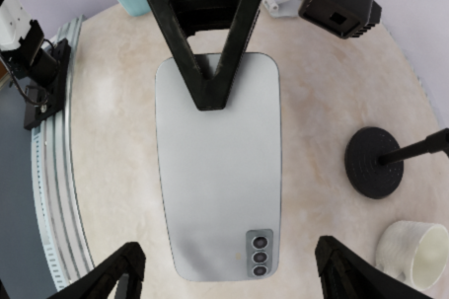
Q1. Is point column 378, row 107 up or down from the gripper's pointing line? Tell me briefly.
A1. You'd move up.

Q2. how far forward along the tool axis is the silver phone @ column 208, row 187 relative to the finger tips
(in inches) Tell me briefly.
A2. About 1.3 inches along the axis.

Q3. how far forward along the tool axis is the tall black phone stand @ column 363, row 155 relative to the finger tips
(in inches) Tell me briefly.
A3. About 6.5 inches along the axis.

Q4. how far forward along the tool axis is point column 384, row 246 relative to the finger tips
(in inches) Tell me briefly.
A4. About 3.0 inches along the axis.

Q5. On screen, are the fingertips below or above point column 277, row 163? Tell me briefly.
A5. The fingertips appear below point column 277, row 163 in the photo.

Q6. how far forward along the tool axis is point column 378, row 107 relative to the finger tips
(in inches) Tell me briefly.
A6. About 9.2 inches along the axis.

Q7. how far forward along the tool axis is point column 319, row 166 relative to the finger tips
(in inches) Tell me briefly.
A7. About 6.9 inches along the axis.

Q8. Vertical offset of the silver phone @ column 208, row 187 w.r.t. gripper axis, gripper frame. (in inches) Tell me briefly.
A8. 0.6 inches up in the wrist view.

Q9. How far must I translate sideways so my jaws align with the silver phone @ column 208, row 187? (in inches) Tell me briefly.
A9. That's 0.4 inches left.

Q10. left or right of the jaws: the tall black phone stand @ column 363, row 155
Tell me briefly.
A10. From what I can see, right.

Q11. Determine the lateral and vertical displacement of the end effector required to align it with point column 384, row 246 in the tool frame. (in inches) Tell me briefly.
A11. Shift 8.8 inches right and 5.7 inches down.

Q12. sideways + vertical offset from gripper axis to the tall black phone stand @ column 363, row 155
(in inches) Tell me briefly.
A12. It's 7.5 inches right and 1.5 inches down.

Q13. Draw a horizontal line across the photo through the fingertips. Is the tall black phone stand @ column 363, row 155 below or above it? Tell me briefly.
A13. In the photo, the tall black phone stand @ column 363, row 155 is above the fingertips.

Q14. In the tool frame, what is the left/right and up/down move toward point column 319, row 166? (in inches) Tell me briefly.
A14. Move the gripper 4.9 inches right and 2.3 inches down.

